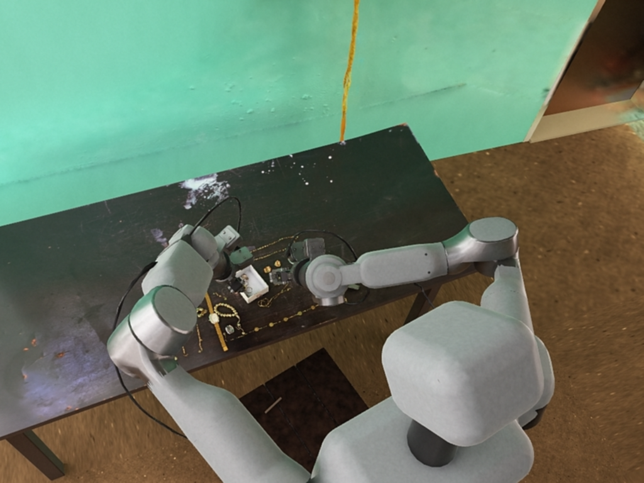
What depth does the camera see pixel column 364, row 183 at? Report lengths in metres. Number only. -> 1.79
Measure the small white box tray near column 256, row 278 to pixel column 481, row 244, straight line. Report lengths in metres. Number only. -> 0.63
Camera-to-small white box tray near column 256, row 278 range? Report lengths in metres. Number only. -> 1.55
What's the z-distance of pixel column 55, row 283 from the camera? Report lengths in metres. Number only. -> 1.48
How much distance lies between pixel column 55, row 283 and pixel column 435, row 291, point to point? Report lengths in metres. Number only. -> 1.16
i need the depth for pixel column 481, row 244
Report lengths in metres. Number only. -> 1.17
